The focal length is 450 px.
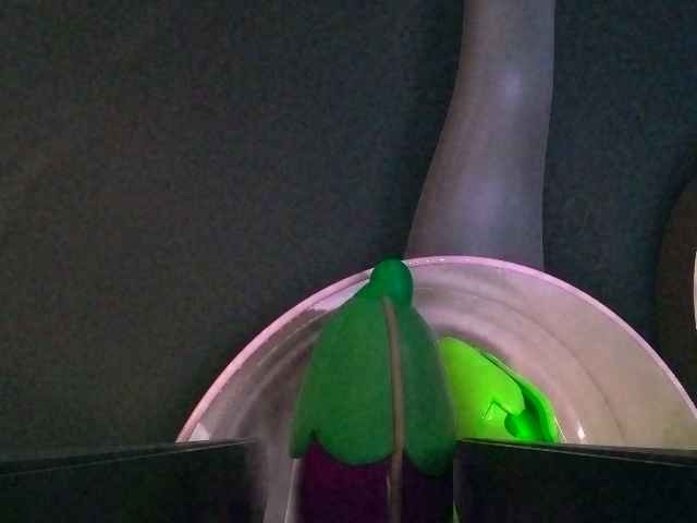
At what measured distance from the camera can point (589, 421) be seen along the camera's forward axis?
0.114m

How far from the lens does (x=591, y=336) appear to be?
0.102m

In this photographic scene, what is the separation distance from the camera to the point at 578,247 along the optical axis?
131mm

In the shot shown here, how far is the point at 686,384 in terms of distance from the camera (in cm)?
12.5

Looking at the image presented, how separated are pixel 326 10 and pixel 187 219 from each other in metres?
0.069

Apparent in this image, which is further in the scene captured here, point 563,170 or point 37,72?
point 563,170

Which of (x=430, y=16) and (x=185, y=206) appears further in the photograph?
(x=430, y=16)

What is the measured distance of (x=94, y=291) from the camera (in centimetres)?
9.8

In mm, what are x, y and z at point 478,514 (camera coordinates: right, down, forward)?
(19, 37, 66)

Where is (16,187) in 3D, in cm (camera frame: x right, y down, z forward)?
(-7.2, -1.6, 9.7)

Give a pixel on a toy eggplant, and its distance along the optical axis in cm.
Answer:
(378, 424), 6.5 cm

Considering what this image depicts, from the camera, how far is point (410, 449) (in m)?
0.065

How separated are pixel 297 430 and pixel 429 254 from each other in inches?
1.70

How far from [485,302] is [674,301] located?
2.45 inches

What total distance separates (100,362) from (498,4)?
11.7cm

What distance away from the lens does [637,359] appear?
0.098 m

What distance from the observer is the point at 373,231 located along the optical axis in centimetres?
11.6

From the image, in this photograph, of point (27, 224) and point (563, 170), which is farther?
point (563, 170)
